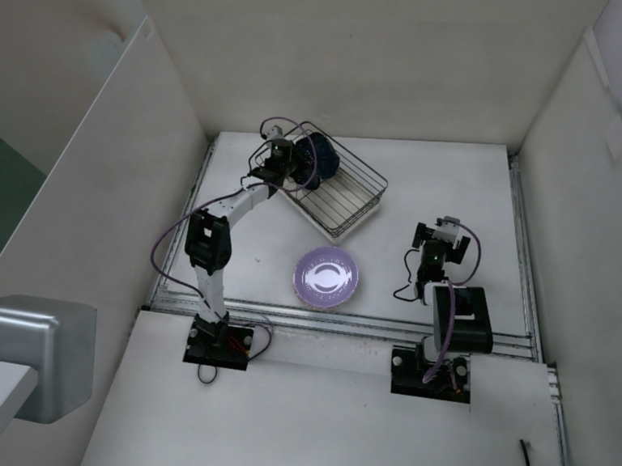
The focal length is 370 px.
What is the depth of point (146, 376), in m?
1.087
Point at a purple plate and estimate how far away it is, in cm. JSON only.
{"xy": [319, 268], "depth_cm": 116.1}
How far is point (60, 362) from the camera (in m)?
0.133
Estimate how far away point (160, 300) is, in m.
1.216
